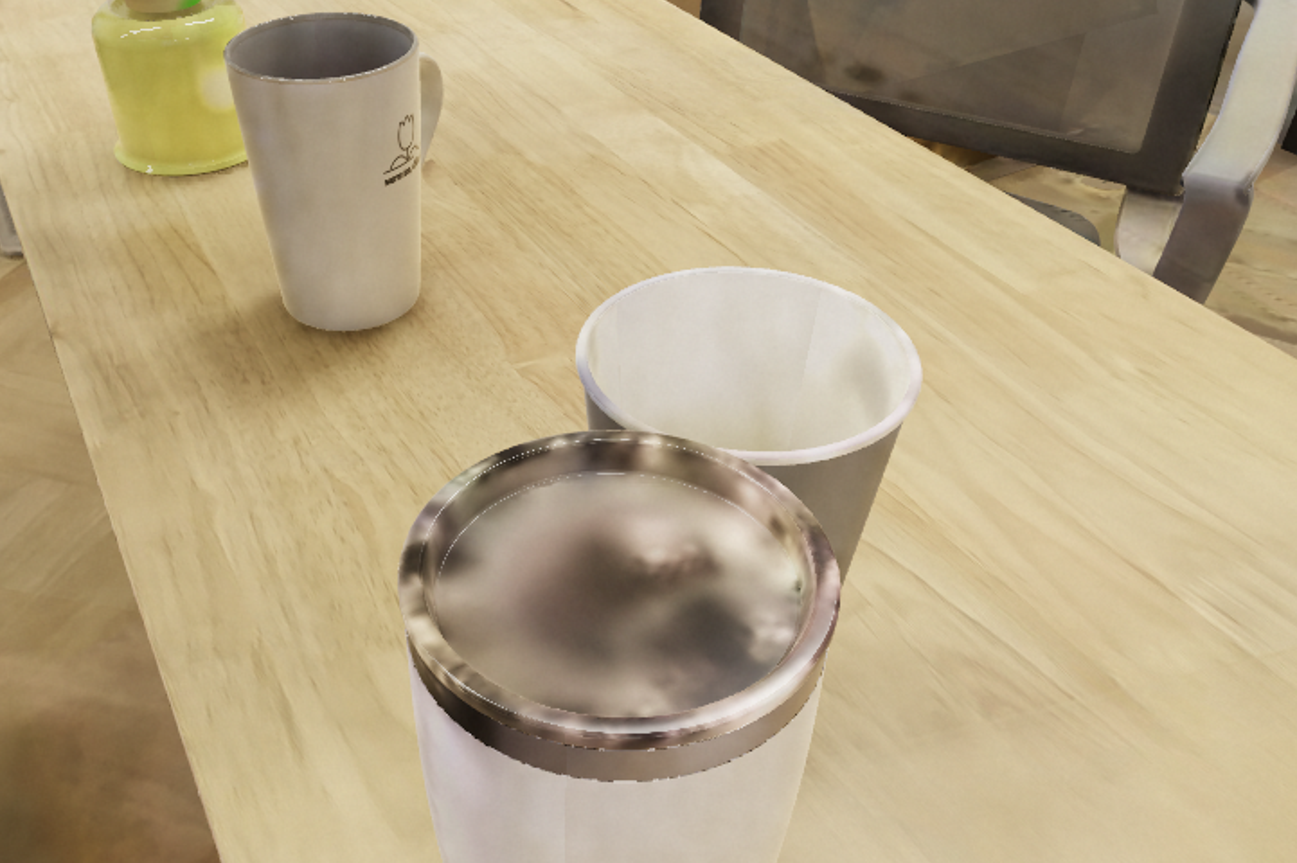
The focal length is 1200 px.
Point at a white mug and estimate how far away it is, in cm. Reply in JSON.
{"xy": [367, 85], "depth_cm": 50.2}
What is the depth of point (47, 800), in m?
1.182
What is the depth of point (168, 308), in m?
0.601
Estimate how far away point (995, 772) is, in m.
0.380
